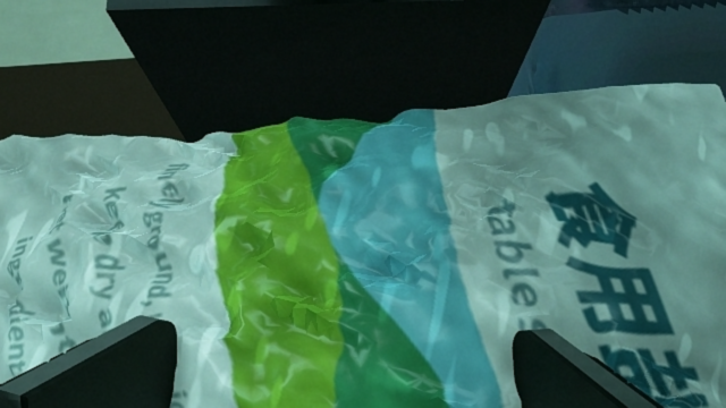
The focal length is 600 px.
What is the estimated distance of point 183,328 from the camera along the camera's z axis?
13.4cm

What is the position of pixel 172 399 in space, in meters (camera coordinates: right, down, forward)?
(-0.042, 0.043, 0.132)

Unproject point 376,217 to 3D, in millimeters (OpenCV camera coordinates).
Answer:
(3, 3, 144)

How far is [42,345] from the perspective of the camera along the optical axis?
14.0 cm

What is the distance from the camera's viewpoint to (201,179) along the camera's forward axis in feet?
0.50

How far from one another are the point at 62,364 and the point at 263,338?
1.61 inches

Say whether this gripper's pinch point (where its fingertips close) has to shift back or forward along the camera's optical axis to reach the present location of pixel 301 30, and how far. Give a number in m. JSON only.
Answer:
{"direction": "forward", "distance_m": 0.049}

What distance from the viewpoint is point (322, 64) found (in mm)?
220

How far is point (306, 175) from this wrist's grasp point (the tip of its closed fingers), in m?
0.04

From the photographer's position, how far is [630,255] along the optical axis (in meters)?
0.15

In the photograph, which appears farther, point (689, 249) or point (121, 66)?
point (121, 66)

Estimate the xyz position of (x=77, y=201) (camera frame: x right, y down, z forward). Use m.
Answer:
(-0.072, -0.001, 0.152)

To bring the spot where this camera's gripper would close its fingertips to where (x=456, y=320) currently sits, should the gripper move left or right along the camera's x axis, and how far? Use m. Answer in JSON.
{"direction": "right", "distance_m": 0.026}

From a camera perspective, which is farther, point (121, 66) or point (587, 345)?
point (121, 66)

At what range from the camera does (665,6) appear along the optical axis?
14.71 inches

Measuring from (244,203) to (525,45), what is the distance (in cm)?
12.4

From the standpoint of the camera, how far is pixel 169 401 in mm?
131

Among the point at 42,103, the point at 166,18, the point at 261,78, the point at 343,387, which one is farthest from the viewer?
the point at 42,103

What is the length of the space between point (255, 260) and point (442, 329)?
0.04 metres

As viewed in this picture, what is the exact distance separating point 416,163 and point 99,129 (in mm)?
653

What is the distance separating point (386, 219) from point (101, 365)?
0.07 metres

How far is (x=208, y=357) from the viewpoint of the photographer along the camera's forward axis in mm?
131

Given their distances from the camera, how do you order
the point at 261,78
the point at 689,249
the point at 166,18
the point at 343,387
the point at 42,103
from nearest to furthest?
the point at 343,387 → the point at 689,249 → the point at 166,18 → the point at 261,78 → the point at 42,103

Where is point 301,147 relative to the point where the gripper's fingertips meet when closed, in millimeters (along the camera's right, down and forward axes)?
(-12, -47, 7)

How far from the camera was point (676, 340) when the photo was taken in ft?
0.47

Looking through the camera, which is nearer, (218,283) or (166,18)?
(218,283)
